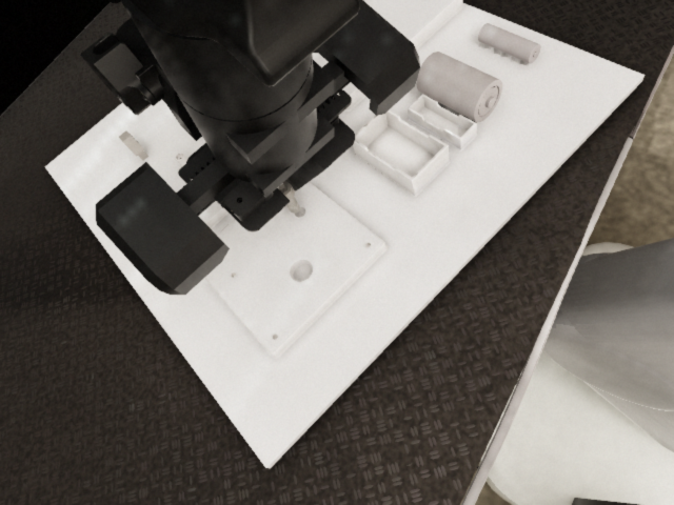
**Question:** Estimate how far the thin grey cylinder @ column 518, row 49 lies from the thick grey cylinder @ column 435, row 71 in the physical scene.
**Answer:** about 7.4cm

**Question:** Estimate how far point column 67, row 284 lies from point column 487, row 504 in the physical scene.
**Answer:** about 88.3cm

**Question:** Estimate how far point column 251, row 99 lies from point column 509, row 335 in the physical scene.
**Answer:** about 21.7cm

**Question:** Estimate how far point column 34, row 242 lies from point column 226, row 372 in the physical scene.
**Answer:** about 25.5cm

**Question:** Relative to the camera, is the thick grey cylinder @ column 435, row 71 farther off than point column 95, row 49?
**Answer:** yes

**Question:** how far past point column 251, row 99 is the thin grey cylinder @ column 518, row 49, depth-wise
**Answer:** about 20.5cm

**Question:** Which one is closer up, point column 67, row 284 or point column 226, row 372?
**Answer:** point column 226, row 372

